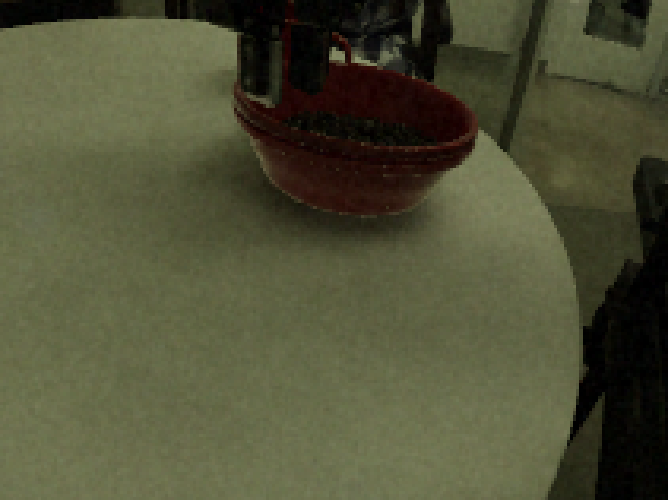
The direct distance between the surface at (112, 58) and the red bowl at pixel (324, 175) works out to 402 mm.
Comparing how far the red bowl at pixel (324, 175) and the surface at (159, 340) are from the camera, the farther is the red bowl at pixel (324, 175).
When the surface at (42, 115) and the surface at (39, 318) are compared by camera distance, the farther is the surface at (42, 115).
Of the surface at (362, 87) and the surface at (80, 330), the shallower in depth is the surface at (80, 330).
Along the camera's viewing axis, the surface at (112, 58) is 606 mm out.
